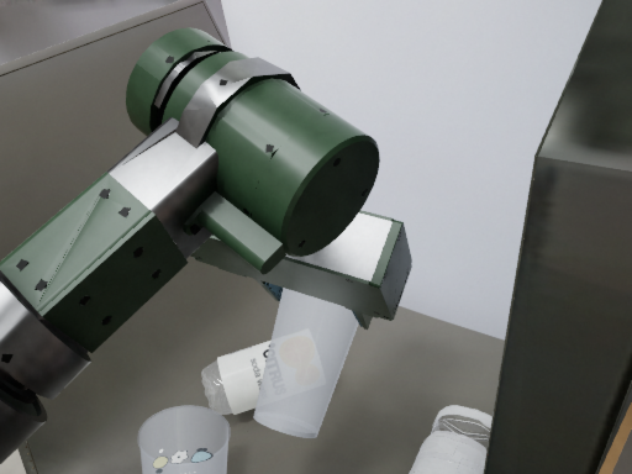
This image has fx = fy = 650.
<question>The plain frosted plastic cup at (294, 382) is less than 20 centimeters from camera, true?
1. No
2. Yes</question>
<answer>1</answer>
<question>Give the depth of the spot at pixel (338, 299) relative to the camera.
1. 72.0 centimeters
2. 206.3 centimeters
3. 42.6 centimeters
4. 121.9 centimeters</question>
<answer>3</answer>
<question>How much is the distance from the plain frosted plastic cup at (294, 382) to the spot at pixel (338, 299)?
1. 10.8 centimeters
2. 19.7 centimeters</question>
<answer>1</answer>
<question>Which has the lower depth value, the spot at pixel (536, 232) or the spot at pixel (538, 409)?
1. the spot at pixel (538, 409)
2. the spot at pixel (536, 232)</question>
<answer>2</answer>
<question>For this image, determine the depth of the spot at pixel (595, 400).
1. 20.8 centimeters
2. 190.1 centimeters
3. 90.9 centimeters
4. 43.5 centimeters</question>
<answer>1</answer>
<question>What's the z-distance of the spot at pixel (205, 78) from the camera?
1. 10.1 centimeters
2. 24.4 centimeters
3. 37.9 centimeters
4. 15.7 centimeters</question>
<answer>2</answer>
